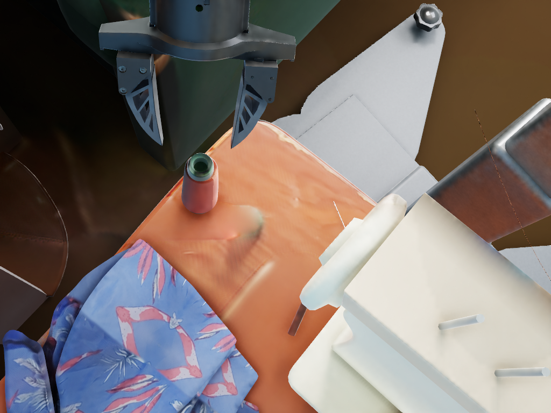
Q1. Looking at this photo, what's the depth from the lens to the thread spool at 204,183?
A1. About 55.7 centimetres.

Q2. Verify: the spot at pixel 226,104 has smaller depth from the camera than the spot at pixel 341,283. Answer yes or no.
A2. no

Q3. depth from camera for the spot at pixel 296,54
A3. The camera is 150.3 centimetres from the spot at pixel 296,54.

